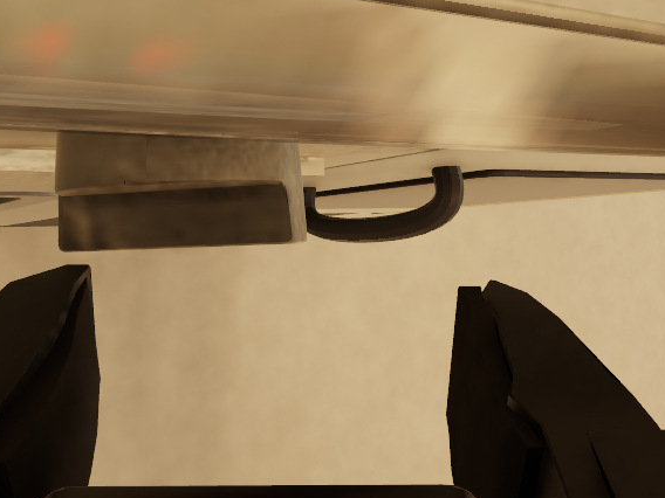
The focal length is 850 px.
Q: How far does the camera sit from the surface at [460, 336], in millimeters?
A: It's 117 millimeters away.
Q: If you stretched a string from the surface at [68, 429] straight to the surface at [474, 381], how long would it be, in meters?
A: About 0.049 meters.
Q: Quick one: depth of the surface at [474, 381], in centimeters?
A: Depth: 10.4 centimeters.
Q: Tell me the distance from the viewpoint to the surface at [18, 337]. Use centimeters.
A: About 10.0 centimeters.
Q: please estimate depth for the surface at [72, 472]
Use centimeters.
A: The surface at [72, 472] sits about 10.3 centimeters away.
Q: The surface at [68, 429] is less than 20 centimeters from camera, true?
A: Yes
